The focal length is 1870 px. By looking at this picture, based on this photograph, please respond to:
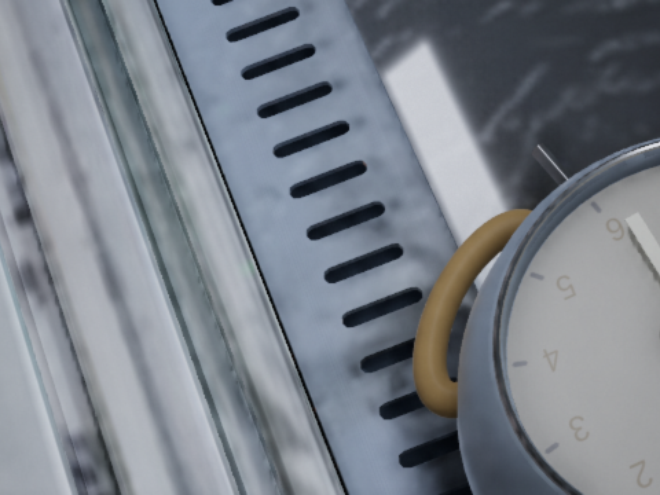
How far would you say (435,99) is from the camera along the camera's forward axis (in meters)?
0.40

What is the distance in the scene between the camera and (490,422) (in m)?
0.31

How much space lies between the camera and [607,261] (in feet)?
1.06

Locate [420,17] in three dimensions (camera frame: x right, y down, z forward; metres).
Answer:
(0.020, -0.050, 0.407)

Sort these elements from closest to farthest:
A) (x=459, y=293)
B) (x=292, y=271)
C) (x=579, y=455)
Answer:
(x=579, y=455)
(x=459, y=293)
(x=292, y=271)

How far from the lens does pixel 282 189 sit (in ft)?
1.29

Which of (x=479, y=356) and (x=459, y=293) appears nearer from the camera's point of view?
(x=479, y=356)

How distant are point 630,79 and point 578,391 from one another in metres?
0.10

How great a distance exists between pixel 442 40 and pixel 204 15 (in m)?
0.06

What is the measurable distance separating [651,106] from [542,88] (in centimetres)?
2.3

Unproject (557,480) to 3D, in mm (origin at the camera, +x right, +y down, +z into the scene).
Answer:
(37, 38, 301)

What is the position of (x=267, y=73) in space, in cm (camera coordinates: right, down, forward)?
(-1.4, -3.8, 40.9)

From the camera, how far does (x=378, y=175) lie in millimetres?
393

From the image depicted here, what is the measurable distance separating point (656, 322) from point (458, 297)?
41mm

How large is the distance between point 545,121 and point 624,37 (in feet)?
0.09

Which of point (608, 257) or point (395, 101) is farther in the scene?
point (395, 101)

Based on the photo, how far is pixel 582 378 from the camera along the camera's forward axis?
314 millimetres

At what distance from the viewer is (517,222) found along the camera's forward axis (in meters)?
0.35

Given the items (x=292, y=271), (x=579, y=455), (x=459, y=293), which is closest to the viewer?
(x=579, y=455)

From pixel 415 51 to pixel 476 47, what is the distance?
0.01 meters

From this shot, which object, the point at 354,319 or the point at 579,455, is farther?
the point at 354,319

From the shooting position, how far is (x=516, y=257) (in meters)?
0.32

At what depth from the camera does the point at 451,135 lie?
1.286ft
